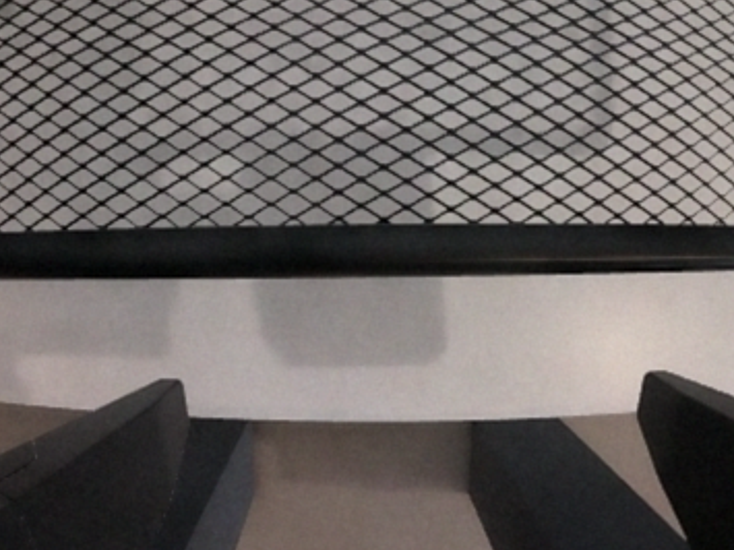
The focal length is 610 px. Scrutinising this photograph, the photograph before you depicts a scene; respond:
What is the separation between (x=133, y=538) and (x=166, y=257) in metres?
0.044

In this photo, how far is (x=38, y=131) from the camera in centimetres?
17.7

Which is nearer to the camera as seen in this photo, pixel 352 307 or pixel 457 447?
pixel 352 307

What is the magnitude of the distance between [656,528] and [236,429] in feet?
1.993

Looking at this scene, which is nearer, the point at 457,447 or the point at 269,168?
the point at 269,168

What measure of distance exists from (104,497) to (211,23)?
5.86 inches

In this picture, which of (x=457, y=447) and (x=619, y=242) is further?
(x=457, y=447)

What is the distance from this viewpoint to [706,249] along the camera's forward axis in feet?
0.260

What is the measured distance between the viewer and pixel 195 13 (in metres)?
0.175

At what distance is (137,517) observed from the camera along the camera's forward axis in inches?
3.32

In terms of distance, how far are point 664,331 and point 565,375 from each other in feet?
0.126

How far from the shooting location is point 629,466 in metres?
0.988

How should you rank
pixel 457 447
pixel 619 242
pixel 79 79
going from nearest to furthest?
pixel 619 242, pixel 79 79, pixel 457 447

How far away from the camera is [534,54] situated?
0.585 feet

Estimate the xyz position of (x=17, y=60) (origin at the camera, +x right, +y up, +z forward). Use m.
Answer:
(-0.118, 0.073, 0.174)

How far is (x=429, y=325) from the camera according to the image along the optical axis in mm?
185

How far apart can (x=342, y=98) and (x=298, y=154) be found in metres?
0.022

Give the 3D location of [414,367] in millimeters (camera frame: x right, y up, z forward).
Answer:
(15, -28, 187)

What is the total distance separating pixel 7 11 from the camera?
172 millimetres

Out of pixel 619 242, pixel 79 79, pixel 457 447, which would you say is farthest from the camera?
pixel 457 447

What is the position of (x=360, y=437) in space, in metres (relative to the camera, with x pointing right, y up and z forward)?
(-0.010, -0.264, 0.968)

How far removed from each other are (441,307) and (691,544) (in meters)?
0.111

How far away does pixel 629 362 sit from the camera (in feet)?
0.618
